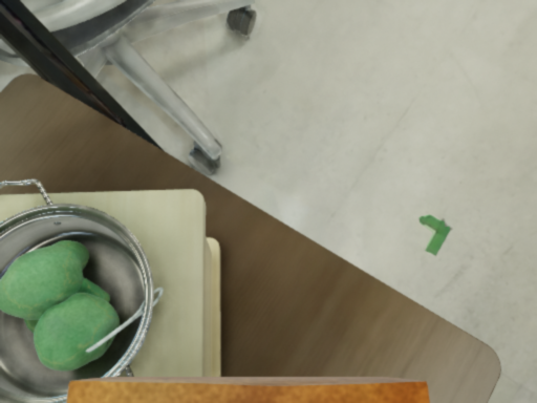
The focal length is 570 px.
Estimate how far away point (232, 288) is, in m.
0.416
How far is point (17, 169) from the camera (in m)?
0.450
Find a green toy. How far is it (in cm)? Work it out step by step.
Position in the image: (50, 294)
Edges: (16, 259), (107, 347)
Span in the image = √((107 − 16)² + (347 − 259)²) = 127 px
True span ≈ 6.1 cm
Depth = focal length × true span / span in the image = 570 × 6.1 / 127 = 27.4 cm
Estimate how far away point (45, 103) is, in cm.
47.0
